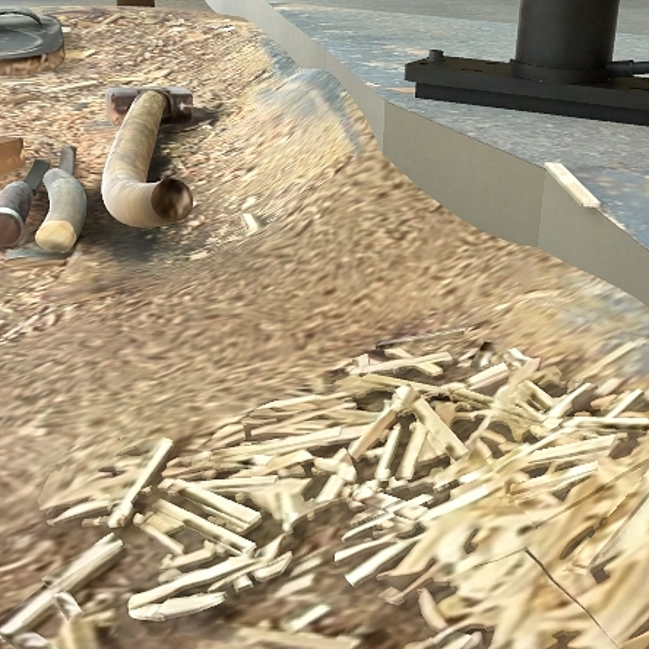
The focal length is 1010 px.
Q: From this vantage point, how far off is the spot at <293, 464>? Answer in centimetres.
A: about 37.6 cm
Q: In this picture, how far from the camera is the spot at <512, 433>? Answer in centimetres.
A: about 34.4 cm
Q: Which is closer to the camera if you compare the spot at <389, 369> and the spot at <21, 145>?
A: the spot at <389, 369>
Q: The spot at <43, 162> is how far from the camera? Answer in centimetres.
A: about 89.7 cm
Q: Depth estimate for the spot at <643, 515>, please. Answer in centimetres.
A: about 27.6 cm
Q: Work out how far the spot at <443, 72> is from the camera's viewpoint. Answer in centimetres.
A: about 64.3 cm
